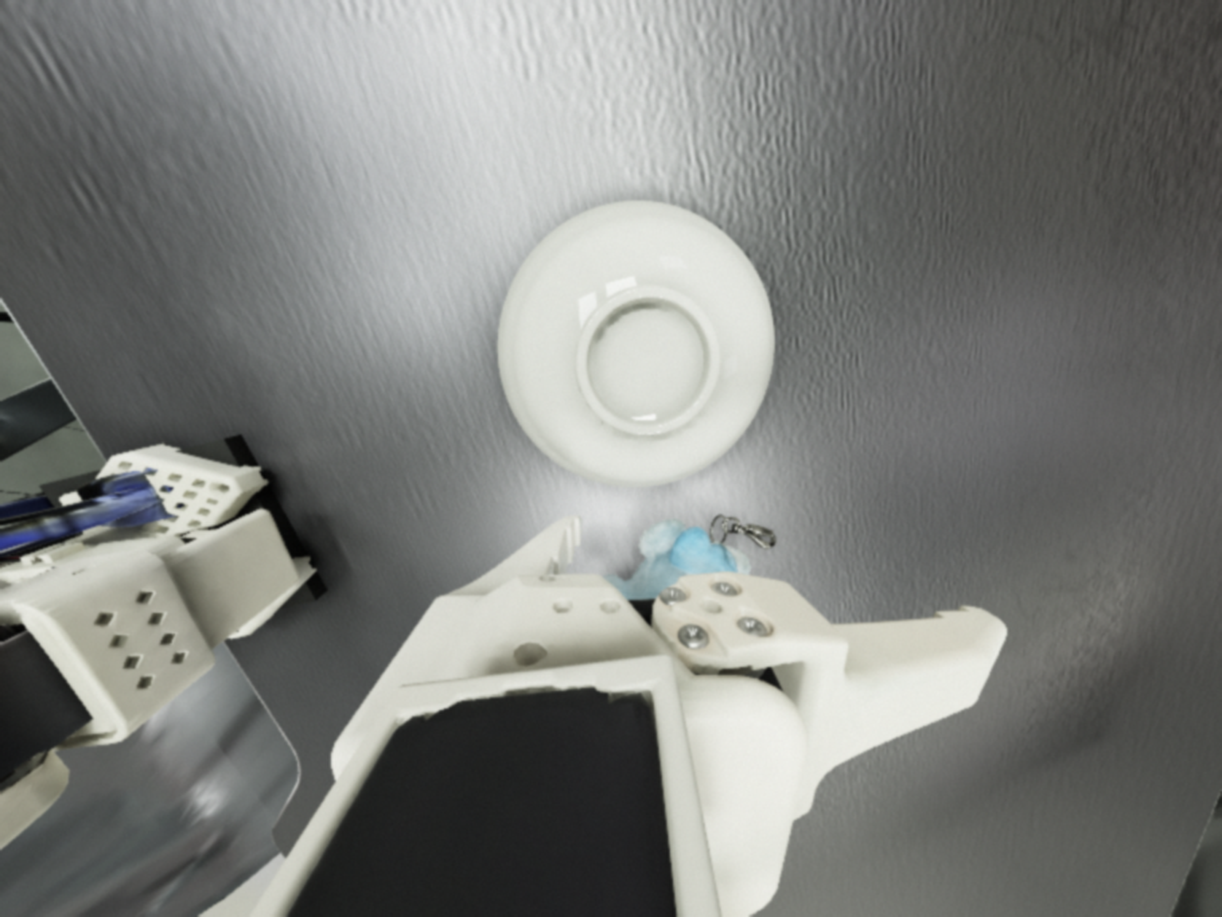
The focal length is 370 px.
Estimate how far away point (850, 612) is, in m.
0.240
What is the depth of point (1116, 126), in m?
0.166
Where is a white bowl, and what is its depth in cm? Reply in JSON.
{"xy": [653, 394], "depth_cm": 14.7}
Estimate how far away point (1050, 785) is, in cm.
29.5
